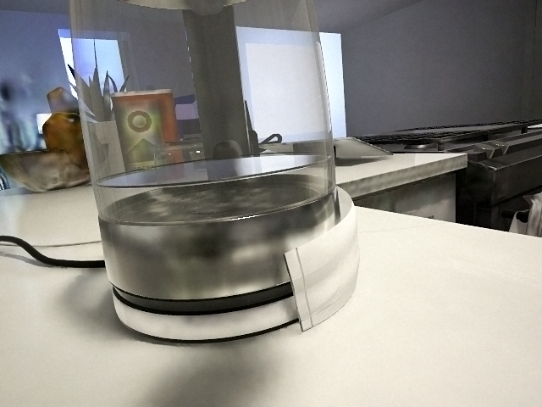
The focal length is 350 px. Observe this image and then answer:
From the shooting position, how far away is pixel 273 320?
0.173m

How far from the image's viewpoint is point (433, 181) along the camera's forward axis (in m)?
0.772

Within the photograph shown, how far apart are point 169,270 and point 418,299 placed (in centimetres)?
13.2

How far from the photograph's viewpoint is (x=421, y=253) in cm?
25.5

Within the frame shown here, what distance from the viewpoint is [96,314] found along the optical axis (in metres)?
0.214

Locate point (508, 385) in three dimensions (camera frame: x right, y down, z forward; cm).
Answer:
(8.6, 6.6, 12.6)

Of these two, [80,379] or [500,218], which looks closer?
[80,379]

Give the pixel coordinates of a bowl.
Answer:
(24, 169)

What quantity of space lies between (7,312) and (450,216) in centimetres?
84.8

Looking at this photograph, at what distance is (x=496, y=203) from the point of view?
820 millimetres

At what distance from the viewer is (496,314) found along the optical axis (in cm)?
17.0

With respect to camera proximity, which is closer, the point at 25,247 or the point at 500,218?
the point at 25,247

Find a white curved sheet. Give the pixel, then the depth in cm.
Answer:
(329, 276), 17.6 cm

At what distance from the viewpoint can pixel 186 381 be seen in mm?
146

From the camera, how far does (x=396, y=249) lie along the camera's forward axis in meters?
0.266

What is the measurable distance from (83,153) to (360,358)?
91.4 centimetres

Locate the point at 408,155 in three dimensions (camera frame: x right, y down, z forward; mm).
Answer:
(343, -119, 874)

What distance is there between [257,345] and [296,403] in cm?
4.1

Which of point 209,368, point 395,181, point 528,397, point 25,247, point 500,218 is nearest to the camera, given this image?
point 528,397
